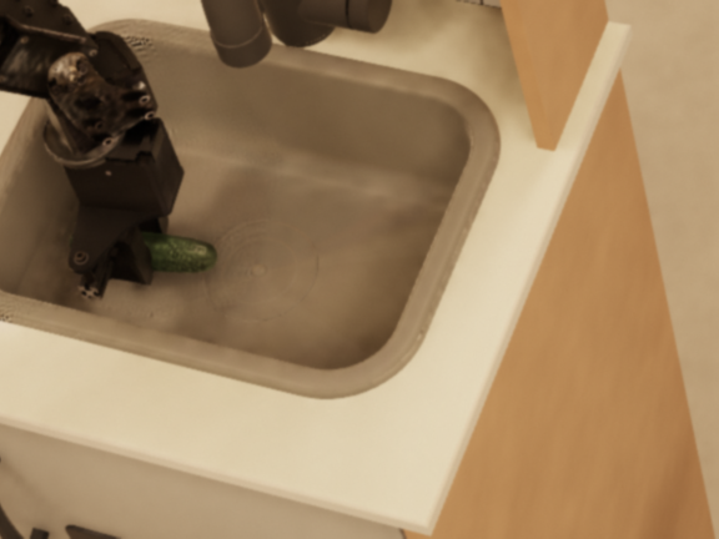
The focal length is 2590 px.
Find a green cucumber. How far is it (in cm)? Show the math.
Position in the image: (180, 256)
Endpoints: (176, 273), (180, 235)
Apparent size = √((180 - 176)² + (273 - 235)²) = 38 px
Real size ≈ 1.9 cm
Distance = focal length · real size / apparent size = 2590 · 1.9 / 38 = 129.5 cm
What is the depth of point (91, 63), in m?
1.17
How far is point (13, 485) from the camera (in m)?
1.31
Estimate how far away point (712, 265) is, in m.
1.96
